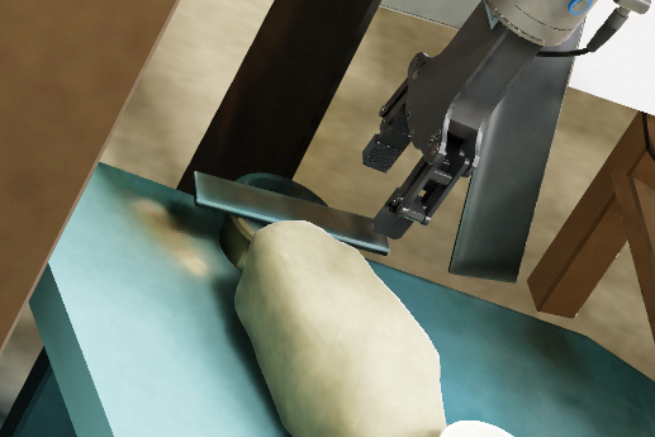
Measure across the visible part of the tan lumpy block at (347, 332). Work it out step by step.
Actual span ≈ 8.7 cm
Edges: (261, 368), (406, 309)
Span in pixels = √((406 − 261)² + (368 − 309)²) = 157 px
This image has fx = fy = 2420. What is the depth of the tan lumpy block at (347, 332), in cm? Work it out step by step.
Depth = focal length × actual span / span in pixels = 2420 × 8.7 / 157 = 134.1 cm
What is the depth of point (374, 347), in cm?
127.5
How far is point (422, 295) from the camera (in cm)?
146.3
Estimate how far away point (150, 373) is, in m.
1.308
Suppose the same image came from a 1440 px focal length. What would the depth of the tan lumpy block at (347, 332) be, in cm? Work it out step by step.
Depth = focal length × actual span / span in pixels = 1440 × 8.7 / 157 = 79.8 cm
